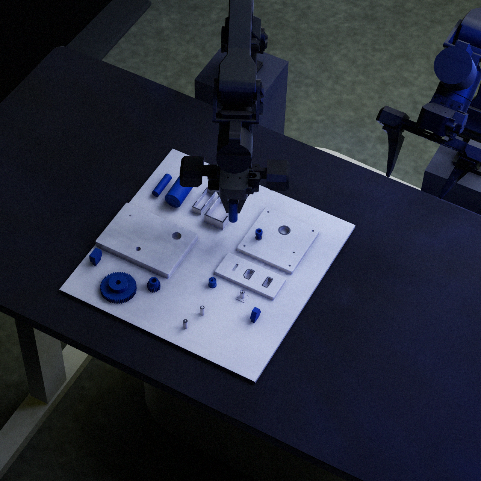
Q1. Does a 0.05m opening suffice to grasp the blue large gear seen at x=126, y=284 across its width?
A1. No

